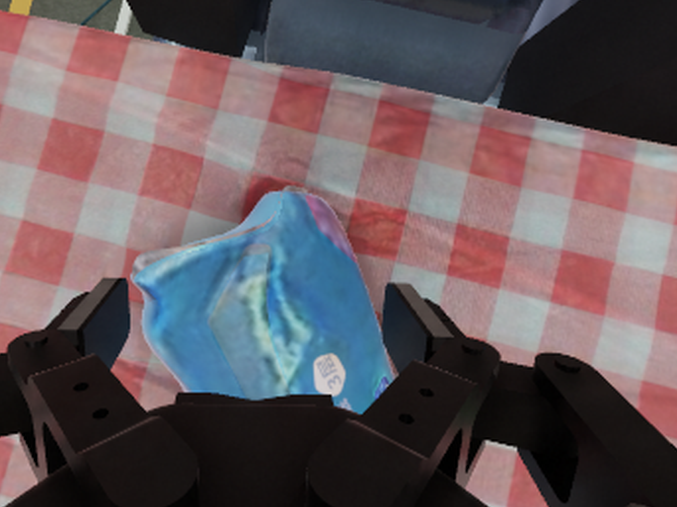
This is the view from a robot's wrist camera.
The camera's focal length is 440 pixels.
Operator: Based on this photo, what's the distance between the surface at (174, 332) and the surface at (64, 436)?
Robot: 14.9 cm
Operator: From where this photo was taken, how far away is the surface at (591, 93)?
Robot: Its depth is about 45.9 cm.
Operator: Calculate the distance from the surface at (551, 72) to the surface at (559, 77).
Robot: They're about 2.4 cm apart.
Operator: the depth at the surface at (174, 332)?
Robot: It's 20.7 cm away.
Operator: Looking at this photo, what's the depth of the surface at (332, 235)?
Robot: 23.4 cm.
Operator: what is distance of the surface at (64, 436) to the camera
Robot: The camera is 6.4 cm from the surface at (64, 436).
